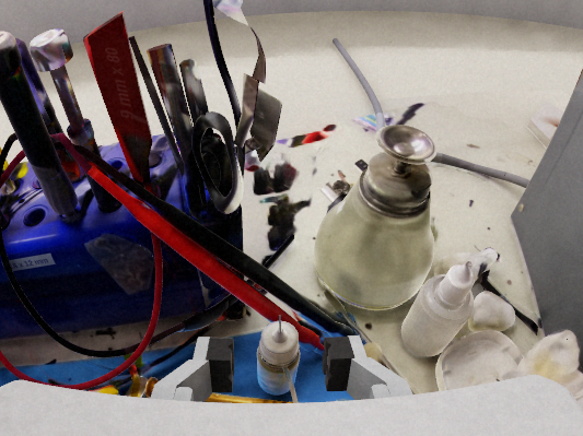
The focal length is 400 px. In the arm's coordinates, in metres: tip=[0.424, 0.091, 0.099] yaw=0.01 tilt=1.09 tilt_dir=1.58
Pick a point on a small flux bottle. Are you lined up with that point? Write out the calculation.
Small flux bottle: at (268, 377)
Going straight down, the gripper lands at: (274, 396)
Offset right in the picture ≈ -0.004 m
Offset up in the picture ≈ 0.002 m
Picture right, in the arm's axes = (cos(yaw), sin(yaw)) = (cos(0.01), sin(0.01)) = (1.000, 0.010)
Picture up, in the arm's axes = (-sin(yaw), cos(yaw)) = (-0.010, 1.000)
Move = offset right × picture right + offset up × picture up = -0.004 × (1.000, 0.010) + 0.002 × (-0.010, 1.000) = (-0.004, 0.002) m
New position = tip + move = (0.424, 0.091) + (-0.004, 0.002) = (0.420, 0.093) m
Distance to move = √((-0.004)² + 0.002²) = 0.004 m
Lined up (within 0.02 m)? 0.004 < 0.02, so yes
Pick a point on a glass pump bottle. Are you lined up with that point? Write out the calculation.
Glass pump bottle: at (392, 271)
Going straight down, the gripper lands at: (274, 396)
Offset right in the picture ≈ 0.070 m
Offset up in the picture ≈ 0.062 m
Picture right, in the arm's axes = (cos(yaw), sin(yaw)) = (cos(0.01), sin(0.01)) = (1.000, 0.010)
Picture up, in the arm's axes = (-sin(yaw), cos(yaw)) = (-0.010, 1.000)
Move = offset right × picture right + offset up × picture up = 0.070 × (1.000, 0.010) + 0.062 × (-0.010, 1.000) = (0.069, 0.063) m
New position = tip + move = (0.424, 0.091) + (0.069, 0.063) = (0.493, 0.154) m
Distance to move = √(0.069² + 0.063²) = 0.093 m
Lined up (within 0.02 m)? 0.093 ≥ 0.02, so no
